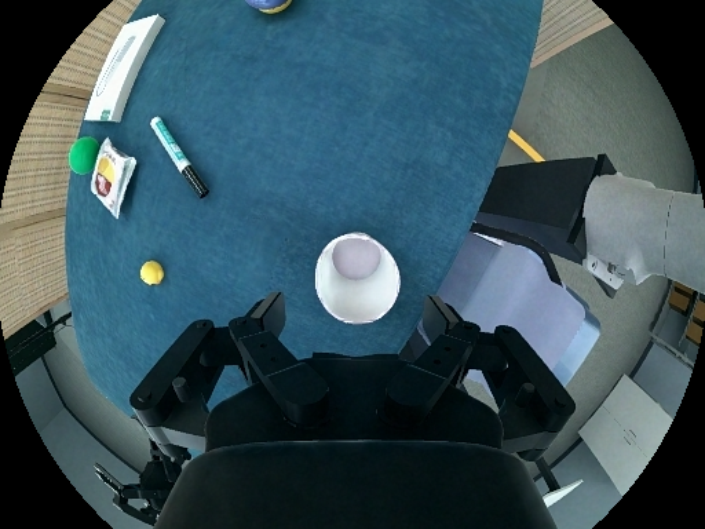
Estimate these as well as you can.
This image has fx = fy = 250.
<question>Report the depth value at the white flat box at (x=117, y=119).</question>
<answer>20.4 cm</answer>
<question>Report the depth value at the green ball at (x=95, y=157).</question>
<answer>20.6 cm</answer>
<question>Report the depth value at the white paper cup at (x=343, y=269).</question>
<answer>26.7 cm</answer>
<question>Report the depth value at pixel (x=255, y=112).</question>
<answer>22.5 cm</answer>
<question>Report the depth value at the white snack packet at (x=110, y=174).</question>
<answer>21.1 cm</answer>
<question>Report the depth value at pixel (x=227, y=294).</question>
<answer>28.3 cm</answer>
